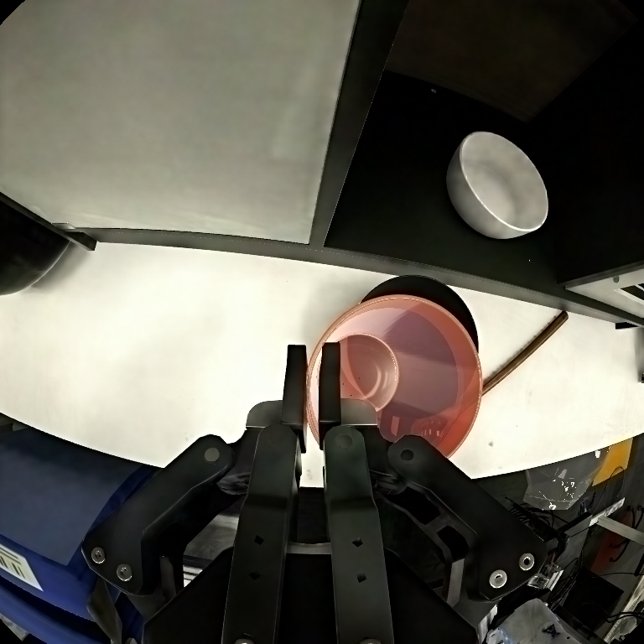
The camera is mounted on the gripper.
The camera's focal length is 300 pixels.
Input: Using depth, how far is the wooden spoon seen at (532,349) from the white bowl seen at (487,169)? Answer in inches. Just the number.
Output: 9.6
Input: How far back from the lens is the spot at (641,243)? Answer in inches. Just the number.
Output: 6.3
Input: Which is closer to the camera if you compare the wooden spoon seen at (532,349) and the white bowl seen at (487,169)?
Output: white bowl
